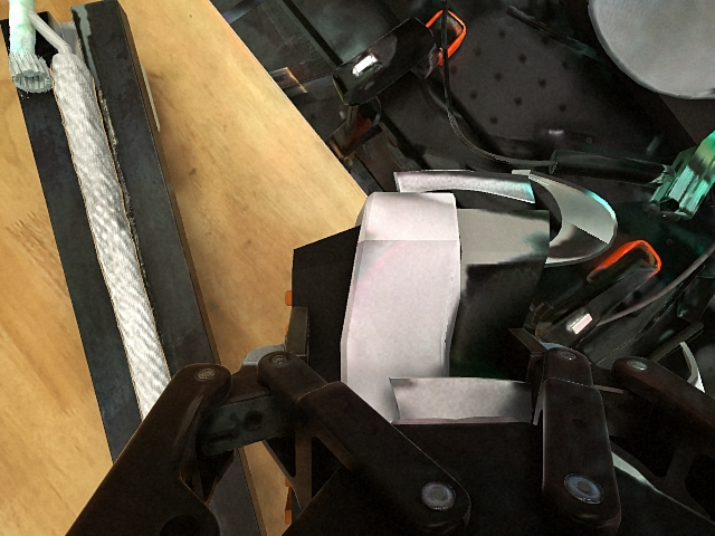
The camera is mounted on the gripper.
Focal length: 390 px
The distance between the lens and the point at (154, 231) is 0.231 m.
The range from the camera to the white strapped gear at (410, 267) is 0.131 m.
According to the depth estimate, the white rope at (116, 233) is 0.216 m from the camera.
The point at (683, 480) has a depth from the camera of 0.094 m.
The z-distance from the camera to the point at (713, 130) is 0.273 m.
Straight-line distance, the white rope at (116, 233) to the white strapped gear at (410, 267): 0.175 m.
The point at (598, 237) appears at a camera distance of 0.176 m.
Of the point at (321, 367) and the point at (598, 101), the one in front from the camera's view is the point at (321, 367).
